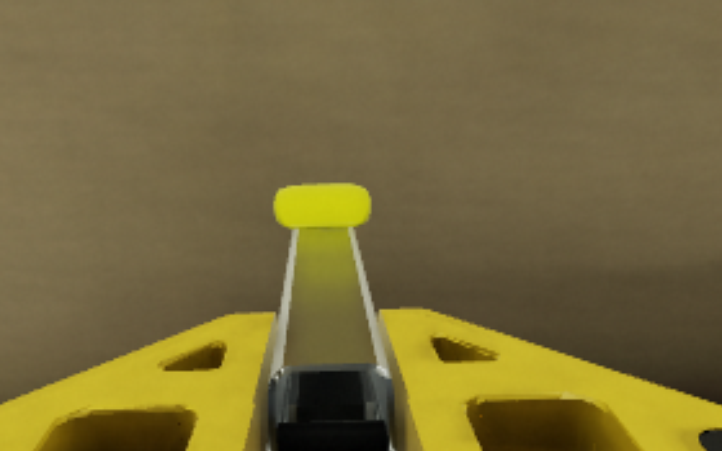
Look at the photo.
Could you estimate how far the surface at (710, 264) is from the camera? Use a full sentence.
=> The surface at (710, 264) is at a depth of 29.9 cm.
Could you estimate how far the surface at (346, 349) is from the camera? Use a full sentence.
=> The surface at (346, 349) is at a depth of 8.1 cm.
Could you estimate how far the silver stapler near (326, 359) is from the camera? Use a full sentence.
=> The silver stapler near (326, 359) is at a depth of 7.9 cm.
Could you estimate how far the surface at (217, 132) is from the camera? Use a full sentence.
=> The surface at (217, 132) is at a depth of 25.0 cm.
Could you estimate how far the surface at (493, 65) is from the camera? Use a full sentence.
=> The surface at (493, 65) is at a depth of 24.2 cm.
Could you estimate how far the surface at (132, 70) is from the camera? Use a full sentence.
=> The surface at (132, 70) is at a depth of 23.5 cm.
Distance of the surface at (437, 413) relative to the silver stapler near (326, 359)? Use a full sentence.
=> The silver stapler near (326, 359) and the surface at (437, 413) are 1.2 cm apart.
